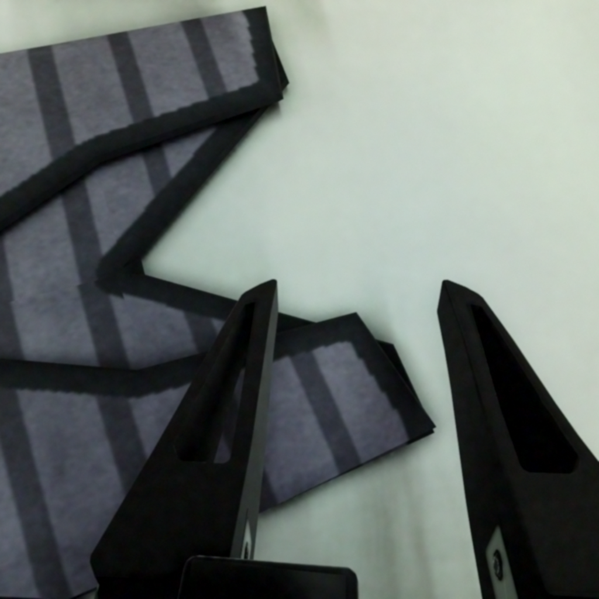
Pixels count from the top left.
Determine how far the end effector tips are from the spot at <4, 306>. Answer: Approximately 0.103m.
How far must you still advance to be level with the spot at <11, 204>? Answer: Still 0.040m.
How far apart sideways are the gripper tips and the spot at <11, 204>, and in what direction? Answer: 0.102m left, roughly.
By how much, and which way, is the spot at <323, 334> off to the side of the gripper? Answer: Something like 0.008m left.
